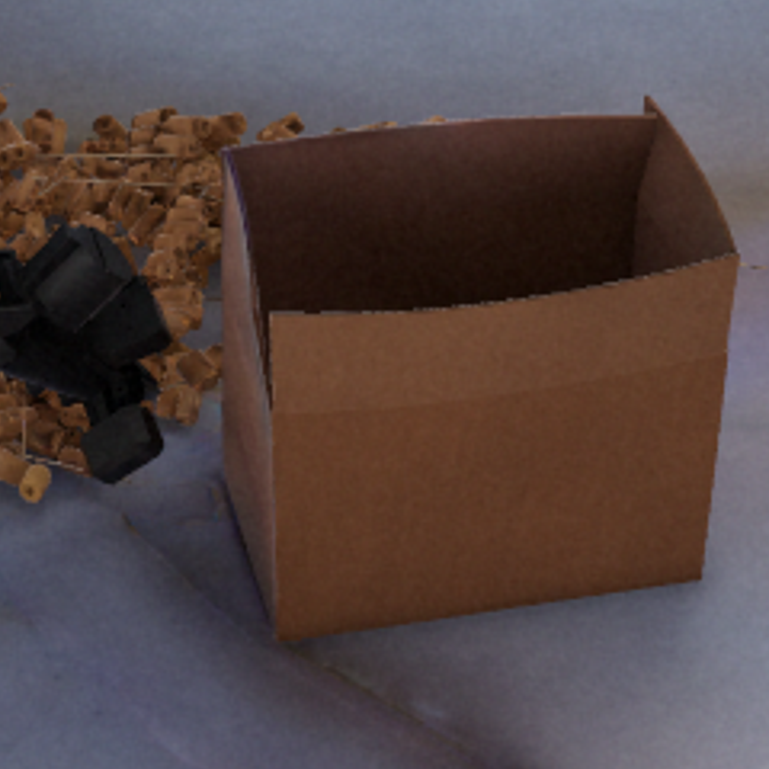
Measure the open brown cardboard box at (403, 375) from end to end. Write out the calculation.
Physical size ≈ 39.5 cm
Edge pixels: (221, 396), (726, 339)
Size in pixels = √((726 - 221)² + (396 - 339)²) = 508 px
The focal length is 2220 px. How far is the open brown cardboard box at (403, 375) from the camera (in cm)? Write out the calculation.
Distance from the camera = focal length · physical size / size in pixels = 2220 · 39.5 / 508 = 172.6 cm
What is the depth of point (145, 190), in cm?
214.2
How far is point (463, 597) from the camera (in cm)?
175.3
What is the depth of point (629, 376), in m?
1.624
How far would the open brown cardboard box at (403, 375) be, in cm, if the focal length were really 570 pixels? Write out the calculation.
Distance from the camera = focal length · physical size / size in pixels = 570 · 39.5 / 508 = 44.3 cm
